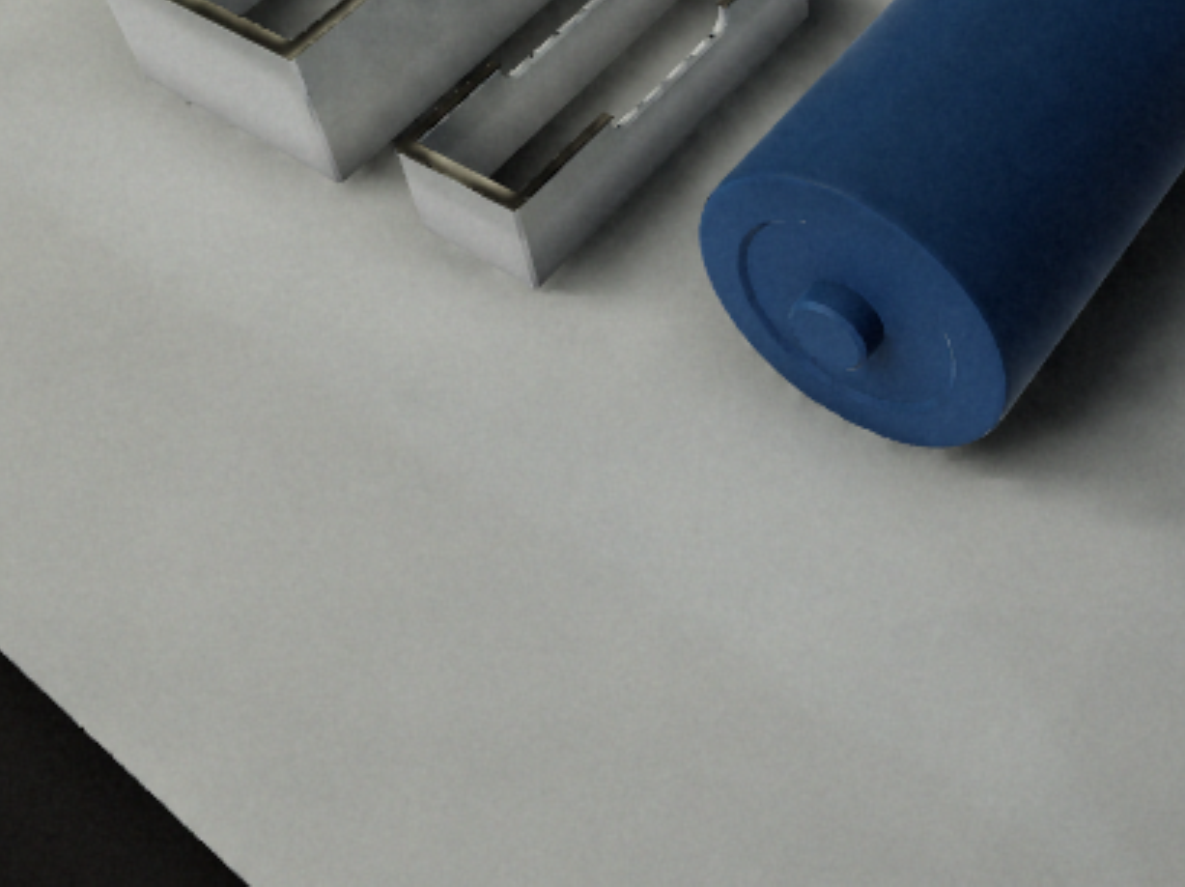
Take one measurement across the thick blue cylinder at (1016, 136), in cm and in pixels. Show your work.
Actual span ≈ 3.1 cm
Edge pixels: (869, 26), (1139, 228)
Span in the image = √((1139 - 869)² + (228 - 26)²) = 337 px
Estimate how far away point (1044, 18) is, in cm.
13.2
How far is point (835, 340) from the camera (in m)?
0.130
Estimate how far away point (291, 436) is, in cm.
15.3
